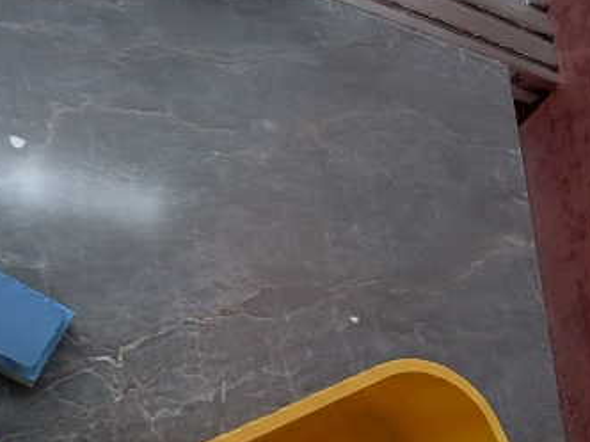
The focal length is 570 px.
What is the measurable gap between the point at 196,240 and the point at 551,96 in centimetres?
35.4

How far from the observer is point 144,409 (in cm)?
24.1

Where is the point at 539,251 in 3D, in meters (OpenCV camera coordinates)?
(0.198, 0.027, 0.475)

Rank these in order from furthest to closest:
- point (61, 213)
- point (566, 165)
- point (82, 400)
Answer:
point (566, 165)
point (61, 213)
point (82, 400)

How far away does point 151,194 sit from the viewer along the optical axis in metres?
0.284

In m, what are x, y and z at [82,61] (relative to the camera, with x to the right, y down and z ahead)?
(-0.106, -0.078, 0.295)

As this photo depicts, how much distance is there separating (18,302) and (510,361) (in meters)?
0.287

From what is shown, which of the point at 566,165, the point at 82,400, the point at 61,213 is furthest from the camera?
the point at 566,165

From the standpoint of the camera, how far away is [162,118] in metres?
0.304

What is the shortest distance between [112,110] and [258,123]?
0.081 m

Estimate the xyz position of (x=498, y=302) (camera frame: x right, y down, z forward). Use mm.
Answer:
(130, 54, 370)

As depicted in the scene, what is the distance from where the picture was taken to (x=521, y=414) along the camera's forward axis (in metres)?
0.344

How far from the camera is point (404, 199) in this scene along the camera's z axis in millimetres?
364

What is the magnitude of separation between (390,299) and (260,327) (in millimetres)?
86

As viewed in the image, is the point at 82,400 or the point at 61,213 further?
the point at 61,213

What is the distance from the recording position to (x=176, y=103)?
1.022 feet

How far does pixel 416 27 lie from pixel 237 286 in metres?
0.251

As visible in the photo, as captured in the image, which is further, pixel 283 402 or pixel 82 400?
pixel 283 402

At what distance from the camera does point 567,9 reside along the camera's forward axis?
1.660 feet

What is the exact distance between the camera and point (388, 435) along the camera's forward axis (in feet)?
0.946

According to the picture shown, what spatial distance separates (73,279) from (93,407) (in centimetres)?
5.7

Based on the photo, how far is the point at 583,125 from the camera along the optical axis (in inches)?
18.32
